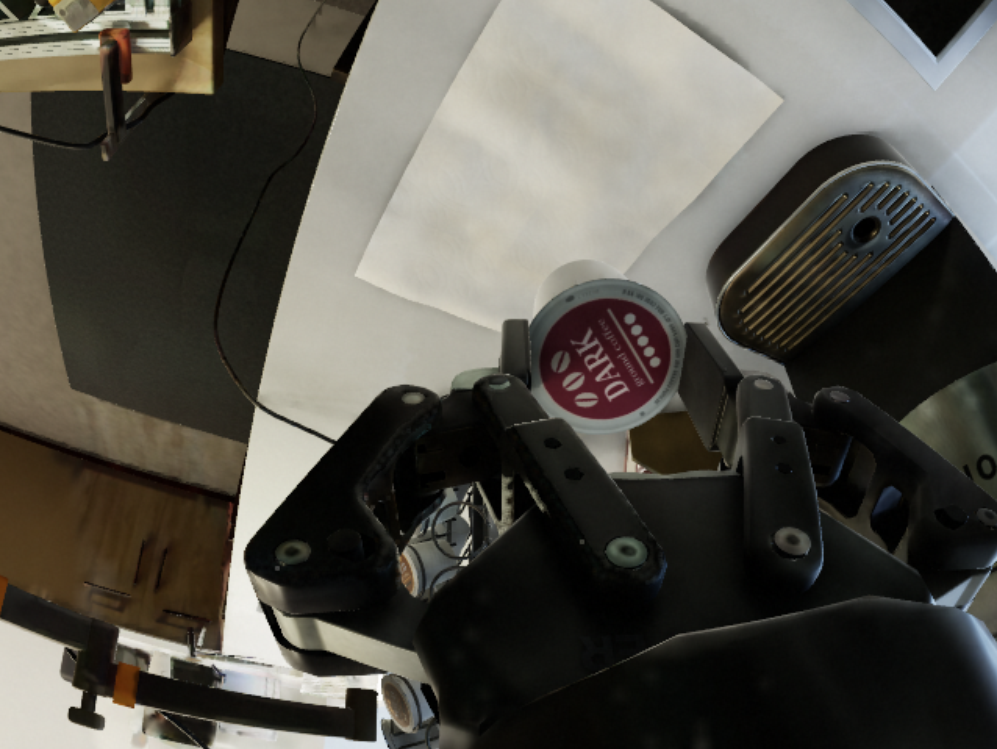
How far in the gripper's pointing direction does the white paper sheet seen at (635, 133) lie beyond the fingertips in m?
0.216
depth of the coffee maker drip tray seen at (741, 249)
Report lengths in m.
0.390
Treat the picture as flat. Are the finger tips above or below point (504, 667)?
above
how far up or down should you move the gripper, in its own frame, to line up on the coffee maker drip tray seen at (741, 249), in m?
down 0.029
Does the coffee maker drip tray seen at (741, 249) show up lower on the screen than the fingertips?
no
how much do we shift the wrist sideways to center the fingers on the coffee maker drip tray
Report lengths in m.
right 0.140
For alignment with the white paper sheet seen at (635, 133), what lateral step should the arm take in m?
right 0.053
